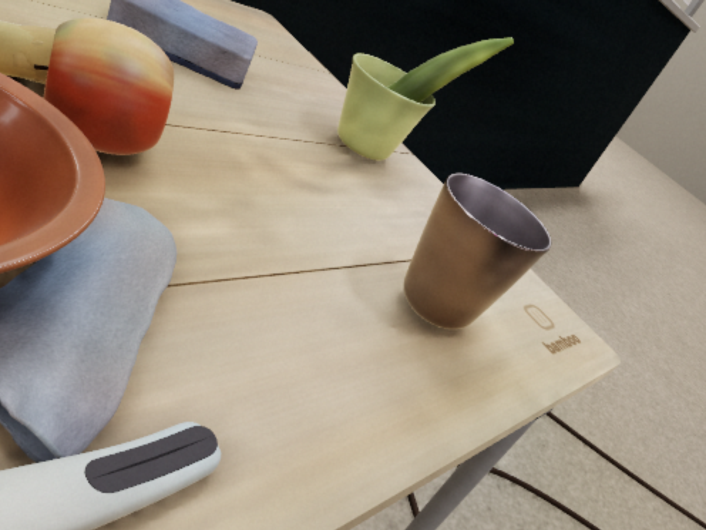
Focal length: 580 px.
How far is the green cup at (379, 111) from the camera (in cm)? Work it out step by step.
Real size: about 6.6 cm
Edge pixels: (348, 84), (406, 135)
Size in the image = sqrt((406 - 348)^2 + (135 - 84)^2) = 77 px
Depth = focal length * real size / size in the image = 580 * 6.6 / 77 = 49.7 cm
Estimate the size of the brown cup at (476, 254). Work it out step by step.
Real size: about 10.1 cm
Edge pixels: (440, 327), (508, 193)
Size in the image = sqrt((508 - 440)^2 + (327 - 193)^2) = 150 px
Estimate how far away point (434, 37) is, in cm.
131.7
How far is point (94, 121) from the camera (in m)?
0.309
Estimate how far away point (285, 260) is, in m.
0.354
